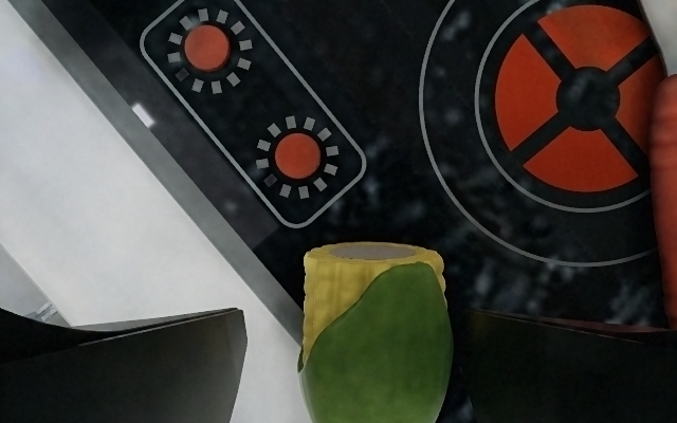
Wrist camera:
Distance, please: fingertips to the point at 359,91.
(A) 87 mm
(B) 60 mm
(B) 60 mm
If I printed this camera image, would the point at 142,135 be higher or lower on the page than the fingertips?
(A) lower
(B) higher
(B) higher
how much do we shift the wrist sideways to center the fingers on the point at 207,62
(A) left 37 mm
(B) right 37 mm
(A) left 37 mm
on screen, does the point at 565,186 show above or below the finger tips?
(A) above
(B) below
(A) above
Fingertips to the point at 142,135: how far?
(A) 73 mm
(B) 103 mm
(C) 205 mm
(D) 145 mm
(A) 73 mm
